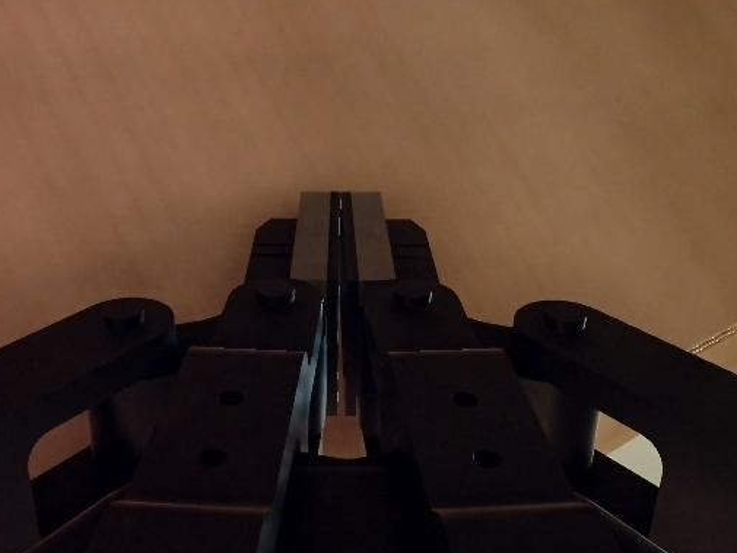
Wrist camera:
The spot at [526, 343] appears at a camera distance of 10.7 centimetres.
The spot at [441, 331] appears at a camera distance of 10.7 centimetres.
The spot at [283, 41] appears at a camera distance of 18.3 centimetres.
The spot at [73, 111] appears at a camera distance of 17.2 centimetres.
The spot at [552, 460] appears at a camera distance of 7.8 centimetres.
